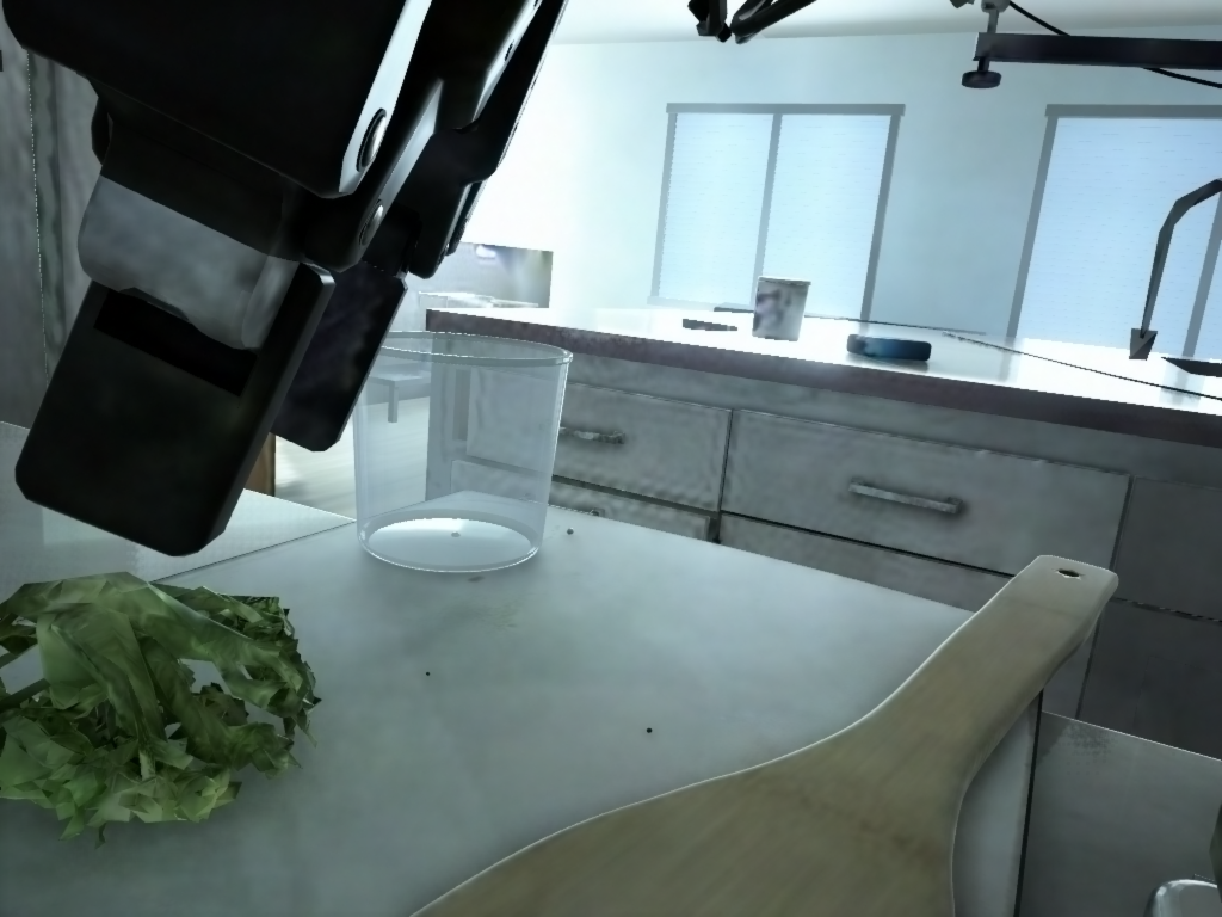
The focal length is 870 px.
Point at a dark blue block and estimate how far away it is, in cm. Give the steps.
Position in the image: (912, 345)
Edges: (847, 343), (930, 351)
Apparent size = sqrt((930 - 847)**2 + (351 - 343)**2) = 83 px
Real size ~ 12.7 cm
Depth = focal length * real size / apparent size = 870 * 12.7 / 83 = 133.1 cm
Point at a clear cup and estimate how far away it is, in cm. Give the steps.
Position in the image: (487, 477)
Edges: (353, 435), (552, 468)
Apparent size = sqrt((552 - 353)**2 + (468 - 435)**2) = 202 px
Real size ~ 6.0 cm
Depth = focal length * real size / apparent size = 870 * 6.0 / 202 = 25.8 cm
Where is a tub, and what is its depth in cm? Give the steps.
Position in the image: (772, 322)
Edges: (754, 306), (804, 311)
Apparent size = sqrt((804 - 754)**2 + (311 - 306)**2) = 50 px
Real size ~ 8.7 cm
Depth = focal length * real size / apparent size = 870 * 8.7 / 50 = 151.4 cm
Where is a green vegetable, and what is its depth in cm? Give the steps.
Position in the image: (85, 650)
Edges: (161, 584), (161, 821)
Apparent size = 821 - 584 = 237 px
Real size ~ 3.6 cm
Depth = focal length * real size / apparent size = 870 * 3.6 / 237 = 13.2 cm
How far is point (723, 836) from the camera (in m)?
0.139
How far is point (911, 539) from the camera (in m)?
1.210
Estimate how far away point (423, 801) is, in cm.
15.1
